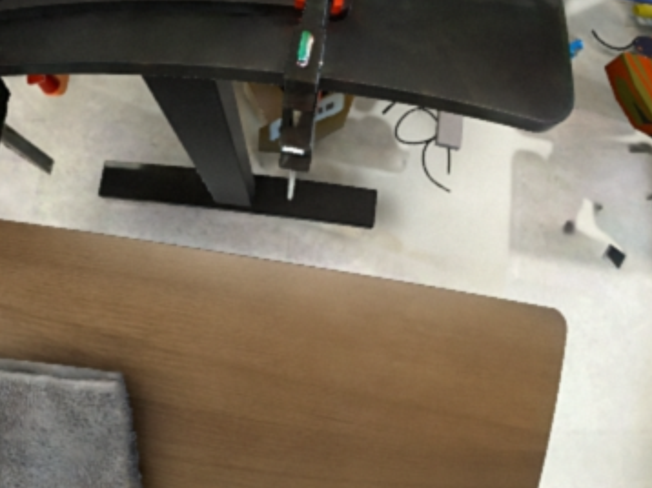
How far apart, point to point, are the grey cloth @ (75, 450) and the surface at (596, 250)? 119.2 centimetres
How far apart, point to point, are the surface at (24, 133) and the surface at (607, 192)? 148.7 centimetres
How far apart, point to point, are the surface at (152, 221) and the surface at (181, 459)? 80.1 centimetres
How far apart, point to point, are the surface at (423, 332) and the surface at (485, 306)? 5.0 centimetres
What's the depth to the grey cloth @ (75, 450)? 26.7 centimetres
